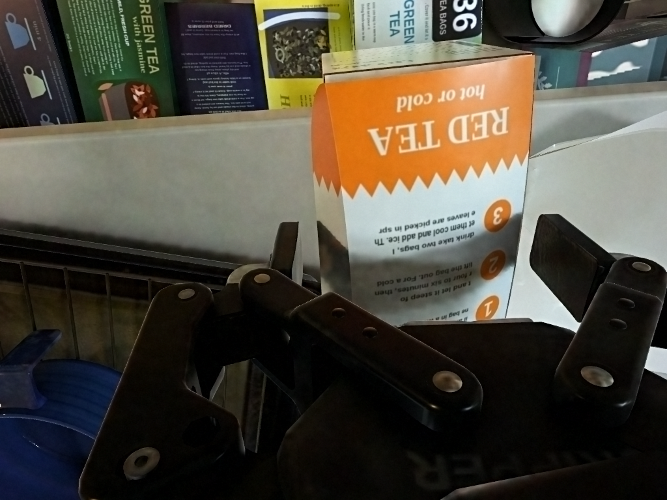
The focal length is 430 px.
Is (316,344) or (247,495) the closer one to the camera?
(247,495)

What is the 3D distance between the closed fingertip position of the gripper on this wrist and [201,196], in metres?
0.129

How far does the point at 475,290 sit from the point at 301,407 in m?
0.086

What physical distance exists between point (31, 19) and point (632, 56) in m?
0.432

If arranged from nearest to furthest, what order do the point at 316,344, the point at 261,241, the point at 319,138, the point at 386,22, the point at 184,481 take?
the point at 184,481 < the point at 316,344 < the point at 319,138 < the point at 261,241 < the point at 386,22

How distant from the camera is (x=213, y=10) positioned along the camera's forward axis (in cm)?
32.5

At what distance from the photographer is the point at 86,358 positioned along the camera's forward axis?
0.290 m

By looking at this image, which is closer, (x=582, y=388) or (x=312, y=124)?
(x=582, y=388)

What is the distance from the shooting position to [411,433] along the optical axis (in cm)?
7.1

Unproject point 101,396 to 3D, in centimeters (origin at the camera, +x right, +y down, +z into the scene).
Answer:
(-12.8, 8.1, 23.7)

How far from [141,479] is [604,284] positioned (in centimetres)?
9.9

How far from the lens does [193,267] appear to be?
231mm

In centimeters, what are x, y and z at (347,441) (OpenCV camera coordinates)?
(0.2, 3.1, 7.0)

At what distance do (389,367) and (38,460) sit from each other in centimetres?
31.5

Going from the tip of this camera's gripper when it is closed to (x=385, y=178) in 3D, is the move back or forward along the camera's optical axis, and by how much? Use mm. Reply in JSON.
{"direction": "back", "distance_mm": 37}

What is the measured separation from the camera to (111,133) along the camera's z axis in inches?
8.88

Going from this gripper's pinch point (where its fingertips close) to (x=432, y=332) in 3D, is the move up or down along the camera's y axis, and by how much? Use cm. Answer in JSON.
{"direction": "down", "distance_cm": 2.8}

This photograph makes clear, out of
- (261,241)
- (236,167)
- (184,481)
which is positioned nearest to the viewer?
(184,481)

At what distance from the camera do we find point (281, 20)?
1.043 feet

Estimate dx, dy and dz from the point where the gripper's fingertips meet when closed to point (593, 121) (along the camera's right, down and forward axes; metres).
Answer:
(0.107, -0.058, 0.056)

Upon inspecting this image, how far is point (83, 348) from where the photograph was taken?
28.6cm

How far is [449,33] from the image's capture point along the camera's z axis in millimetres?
304

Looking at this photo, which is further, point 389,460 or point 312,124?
point 312,124

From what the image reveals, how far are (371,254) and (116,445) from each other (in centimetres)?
9.4

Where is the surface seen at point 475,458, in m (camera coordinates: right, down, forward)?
(0.022, 0.032, 0.067)

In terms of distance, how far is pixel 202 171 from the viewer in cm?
23.5

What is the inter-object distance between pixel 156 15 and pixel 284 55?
0.316 ft
